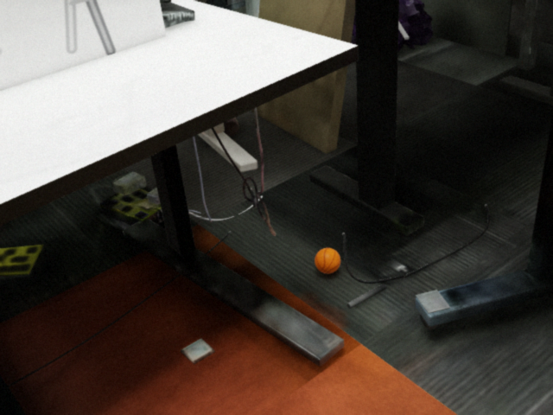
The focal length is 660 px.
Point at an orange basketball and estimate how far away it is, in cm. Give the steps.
Pixel: (332, 258)
Opposite edges: (314, 261), (340, 261)
Size in the image = 340 - 314 = 26 px
Actual size ≈ 6.1 cm
Depth = focal length · actual size / size in the image = 660 · 6.1 / 26 = 154.8 cm
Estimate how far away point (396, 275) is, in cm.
156.5
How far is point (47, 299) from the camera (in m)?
1.581
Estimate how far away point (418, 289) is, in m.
1.520
